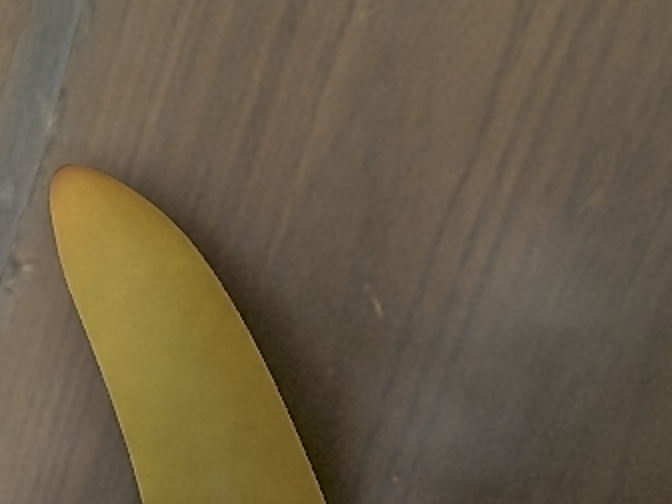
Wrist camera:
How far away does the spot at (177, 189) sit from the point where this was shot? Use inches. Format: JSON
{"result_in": 4.9}
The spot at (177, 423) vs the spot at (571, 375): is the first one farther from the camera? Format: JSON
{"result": false}
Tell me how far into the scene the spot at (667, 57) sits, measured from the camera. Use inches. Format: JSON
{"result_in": 4.7}
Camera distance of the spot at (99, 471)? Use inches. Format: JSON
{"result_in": 4.5}
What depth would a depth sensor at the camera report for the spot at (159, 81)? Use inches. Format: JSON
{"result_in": 5.1}
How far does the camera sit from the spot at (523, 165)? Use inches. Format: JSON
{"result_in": 4.7}
